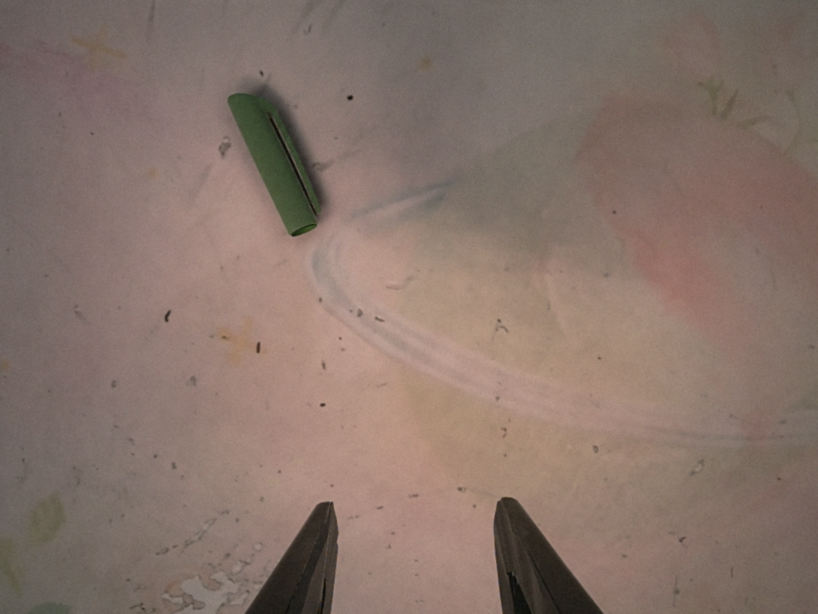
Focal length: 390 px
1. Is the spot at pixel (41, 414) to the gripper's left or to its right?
left
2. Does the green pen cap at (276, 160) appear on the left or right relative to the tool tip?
left
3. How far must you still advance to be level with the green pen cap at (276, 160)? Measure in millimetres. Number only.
104
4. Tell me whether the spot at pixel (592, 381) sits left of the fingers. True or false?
false
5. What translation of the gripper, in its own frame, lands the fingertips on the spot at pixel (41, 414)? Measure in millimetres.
176 left, 39 down, 84 forward
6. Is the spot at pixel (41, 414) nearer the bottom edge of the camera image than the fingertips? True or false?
false
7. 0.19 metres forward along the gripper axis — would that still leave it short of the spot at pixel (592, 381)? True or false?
false
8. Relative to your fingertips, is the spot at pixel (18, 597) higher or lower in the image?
lower
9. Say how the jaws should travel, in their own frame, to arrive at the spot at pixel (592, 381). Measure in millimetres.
81 right, 19 down, 81 forward
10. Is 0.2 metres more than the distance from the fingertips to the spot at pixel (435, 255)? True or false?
true
